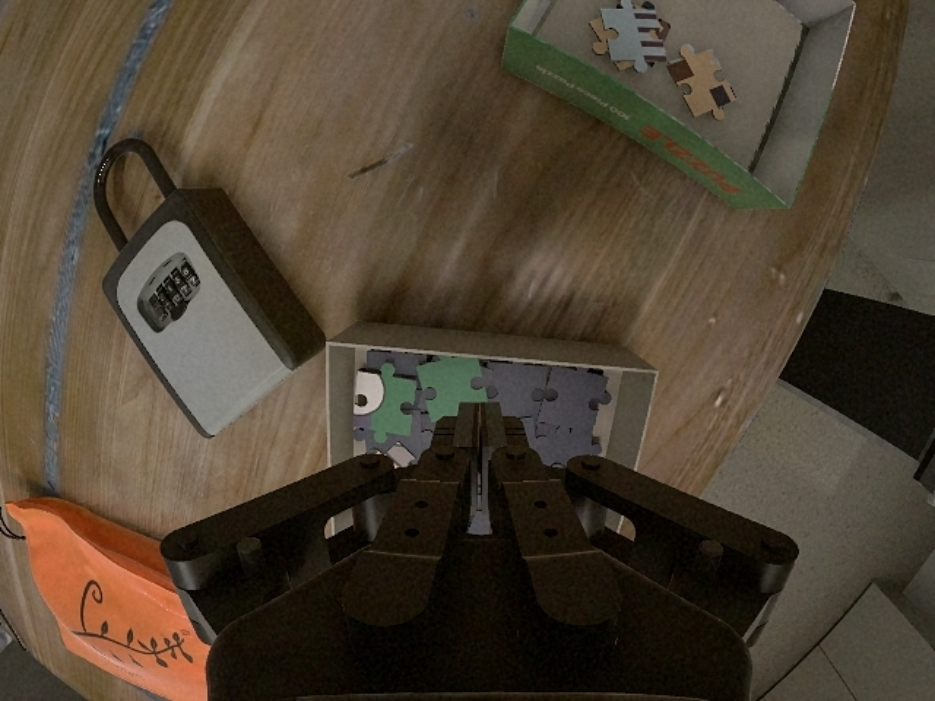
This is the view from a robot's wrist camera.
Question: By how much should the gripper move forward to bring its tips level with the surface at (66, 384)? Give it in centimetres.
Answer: Still 10.3cm.

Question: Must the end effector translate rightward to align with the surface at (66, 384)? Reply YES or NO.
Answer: NO.

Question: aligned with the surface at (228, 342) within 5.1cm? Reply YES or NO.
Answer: NO.

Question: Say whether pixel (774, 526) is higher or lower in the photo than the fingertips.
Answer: Pixel (774, 526) is lower in the photo.

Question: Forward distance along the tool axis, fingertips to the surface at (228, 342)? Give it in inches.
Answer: That'd be 2.5in.

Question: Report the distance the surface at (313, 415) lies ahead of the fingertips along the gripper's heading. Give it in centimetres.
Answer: 10.3cm in the pointing direction.

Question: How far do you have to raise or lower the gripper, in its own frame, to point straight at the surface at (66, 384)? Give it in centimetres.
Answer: The gripper should go 2.6cm down.

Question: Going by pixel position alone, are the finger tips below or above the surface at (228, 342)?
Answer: The finger tips appear below the surface at (228, 342) in the image.

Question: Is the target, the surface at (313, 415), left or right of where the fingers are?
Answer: The surface at (313, 415)? left.

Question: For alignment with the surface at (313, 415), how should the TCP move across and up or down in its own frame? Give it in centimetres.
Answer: Shift 9.8cm left and 3.7cm down.

